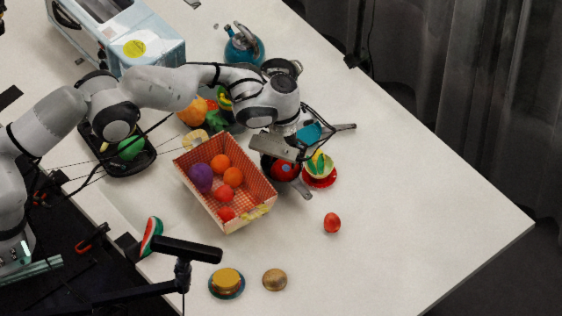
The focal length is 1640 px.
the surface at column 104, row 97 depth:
4.04 m
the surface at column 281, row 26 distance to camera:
4.89 m
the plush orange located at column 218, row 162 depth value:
4.54 m
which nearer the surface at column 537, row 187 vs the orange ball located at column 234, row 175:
the orange ball located at column 234, row 175
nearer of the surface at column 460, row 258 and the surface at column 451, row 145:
the surface at column 460, row 258
